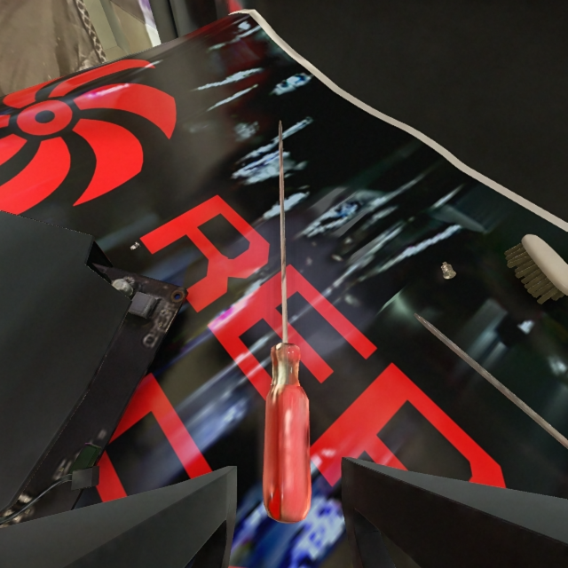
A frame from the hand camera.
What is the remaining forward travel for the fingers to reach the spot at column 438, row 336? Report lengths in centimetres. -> Around 2.8 centimetres
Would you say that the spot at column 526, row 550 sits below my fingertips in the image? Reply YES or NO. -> YES
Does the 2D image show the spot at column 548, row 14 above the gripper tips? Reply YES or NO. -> YES
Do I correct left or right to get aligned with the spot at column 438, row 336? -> Right
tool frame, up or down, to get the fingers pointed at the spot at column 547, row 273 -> Up
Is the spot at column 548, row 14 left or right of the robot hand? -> Right
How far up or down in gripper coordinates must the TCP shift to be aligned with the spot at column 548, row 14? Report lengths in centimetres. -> Up: 23.1 centimetres
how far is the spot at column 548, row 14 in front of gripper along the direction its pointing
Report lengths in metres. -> Around 0.068 metres
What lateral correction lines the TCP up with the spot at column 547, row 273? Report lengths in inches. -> Right: 4.6 inches
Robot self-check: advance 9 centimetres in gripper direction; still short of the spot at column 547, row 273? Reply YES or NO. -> NO
